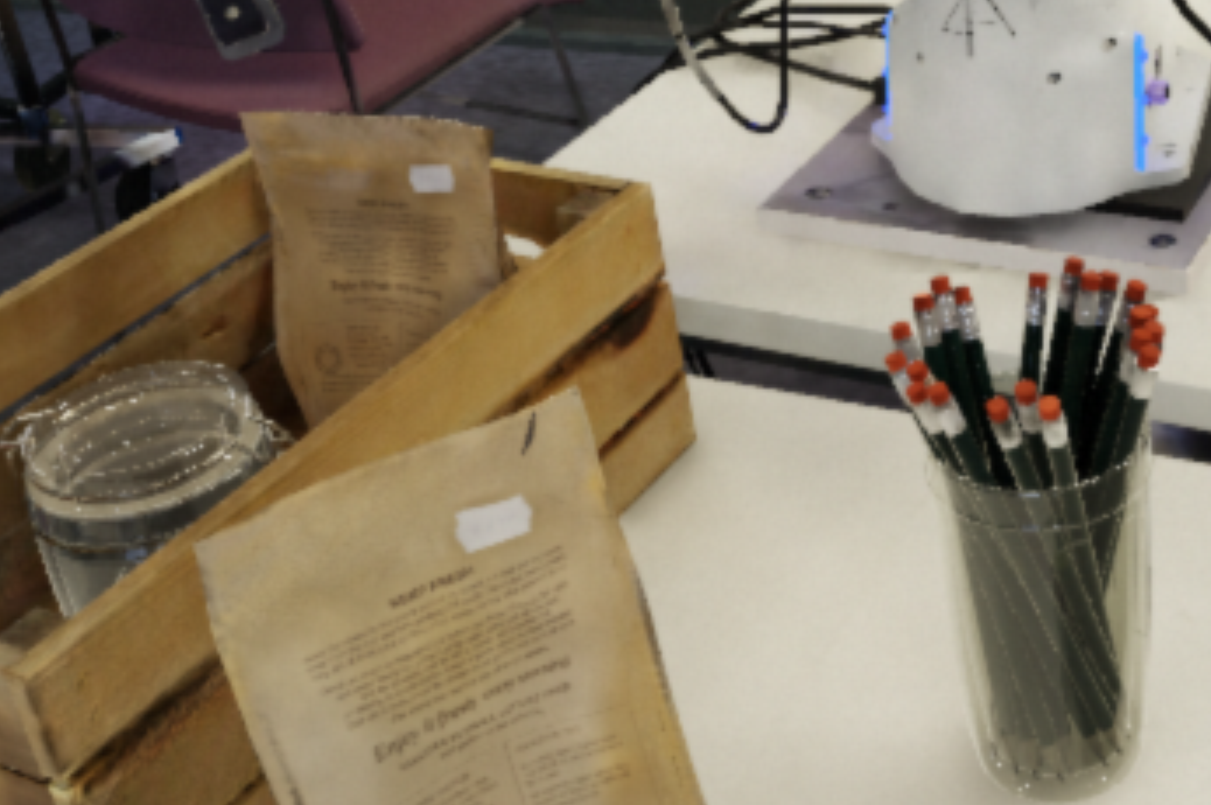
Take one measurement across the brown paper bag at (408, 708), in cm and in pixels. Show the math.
Actual span ≈ 12.7 cm
Edges: (256, 758), (654, 628)
Apparent span = √((654 − 256)² + (758 − 628)²) = 419 px
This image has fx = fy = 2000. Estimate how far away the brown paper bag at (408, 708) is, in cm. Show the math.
Depth = focal length × actual span ÷ apparent span = 2000 × 12.7 ÷ 419 = 60.6 cm
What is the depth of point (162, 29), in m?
2.126
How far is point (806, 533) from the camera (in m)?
0.885
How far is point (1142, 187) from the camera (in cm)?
106.5
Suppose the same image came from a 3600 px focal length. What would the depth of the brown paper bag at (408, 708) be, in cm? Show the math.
Depth = focal length × actual span ÷ apparent span = 3600 × 12.7 ÷ 419 = 109.1 cm
